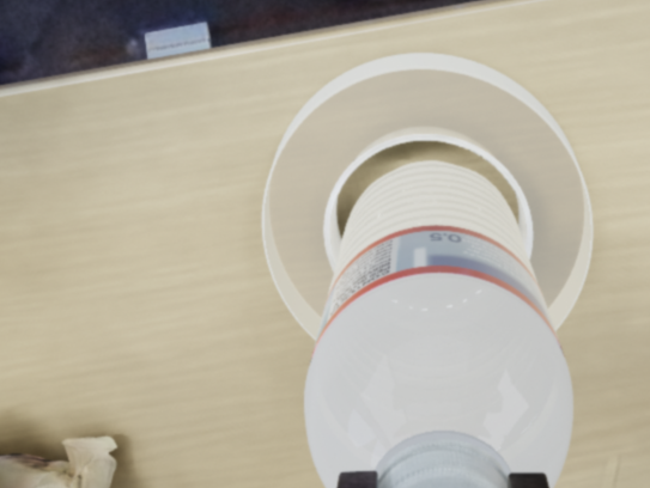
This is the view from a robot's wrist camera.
**Question:** Estimate the distance between the camera and the water bottle at pixel column 479, row 370. In centimeters, please. No need to be exact.
**Answer:** roughly 20 centimetres

**Question:** So how far away from us is the large white ring at pixel column 296, row 235 in this picture in centimeters? No need to be exact.
**Answer:** roughly 38 centimetres

**Question:** In this picture, how far from the camera is pixel column 157, row 78 in centimeters? No need to be exact.
**Answer:** roughly 40 centimetres

**Question:** Distance, the large white ring at pixel column 296, row 235 to the water bottle at pixel column 479, row 370 in centimeters? No need to be exact.
**Answer:** roughly 19 centimetres

**Question:** How far does pixel column 143, row 218 lie from the point of view of this shot in centimeters? No need to be exact.
**Answer:** roughly 42 centimetres

**Question:** Pixel column 617, row 18 is how far from the camera in centimeters? No need to be exact.
**Answer:** roughly 38 centimetres

**Question:** Is pixel column 170, row 135 less than 63 centimetres away from where the picture was taken? Answer yes or no.
**Answer:** yes

